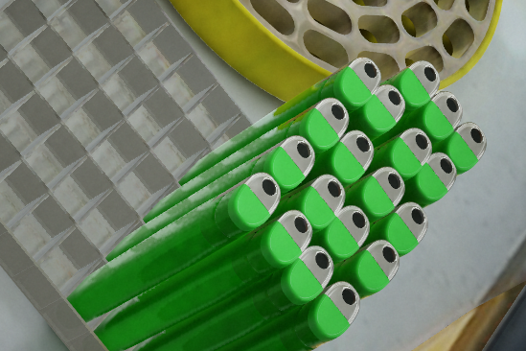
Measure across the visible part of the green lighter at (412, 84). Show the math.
True size ~ 1.2 cm
Edges: (403, 69), (424, 104)
Size in the image = sqrt((424 - 403)**2 + (104 - 69)**2) = 41 px
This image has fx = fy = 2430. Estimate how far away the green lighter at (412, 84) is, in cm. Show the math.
Depth = focal length * true size / size in the image = 2430 * 1.2 / 41 = 71.1 cm
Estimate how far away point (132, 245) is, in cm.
68.3
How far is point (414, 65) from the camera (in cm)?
69.7
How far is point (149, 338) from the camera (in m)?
0.683
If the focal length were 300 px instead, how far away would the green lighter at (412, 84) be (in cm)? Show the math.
Depth = focal length * true size / size in the image = 300 * 1.2 / 41 = 8.8 cm
